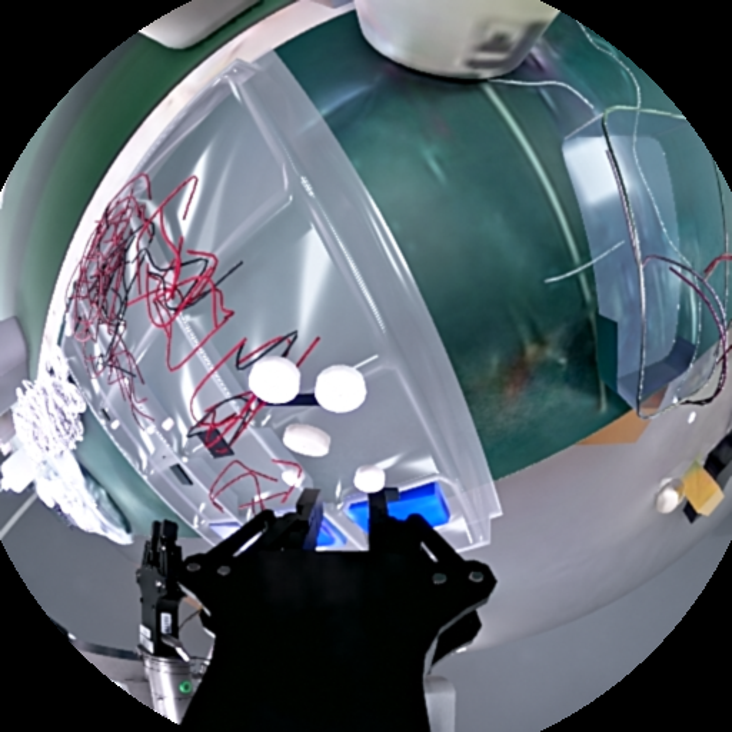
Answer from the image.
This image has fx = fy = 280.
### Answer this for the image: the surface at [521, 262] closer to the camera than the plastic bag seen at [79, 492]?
yes

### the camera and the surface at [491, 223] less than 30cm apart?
yes

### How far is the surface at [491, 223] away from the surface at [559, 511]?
178cm

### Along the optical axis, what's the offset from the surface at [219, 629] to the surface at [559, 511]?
117cm

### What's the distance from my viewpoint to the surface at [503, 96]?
9cm

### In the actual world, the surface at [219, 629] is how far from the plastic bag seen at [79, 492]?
61cm

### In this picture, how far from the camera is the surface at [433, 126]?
10cm

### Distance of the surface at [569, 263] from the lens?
12cm

